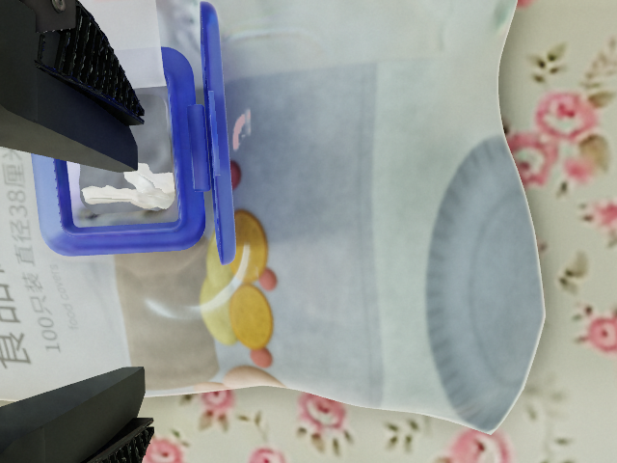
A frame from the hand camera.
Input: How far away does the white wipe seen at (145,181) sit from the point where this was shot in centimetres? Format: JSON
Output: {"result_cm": 20}
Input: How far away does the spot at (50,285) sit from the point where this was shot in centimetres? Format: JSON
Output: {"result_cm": 21}
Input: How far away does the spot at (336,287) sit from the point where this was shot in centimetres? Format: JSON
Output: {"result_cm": 17}
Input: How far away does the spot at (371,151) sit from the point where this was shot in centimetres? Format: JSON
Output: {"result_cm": 16}
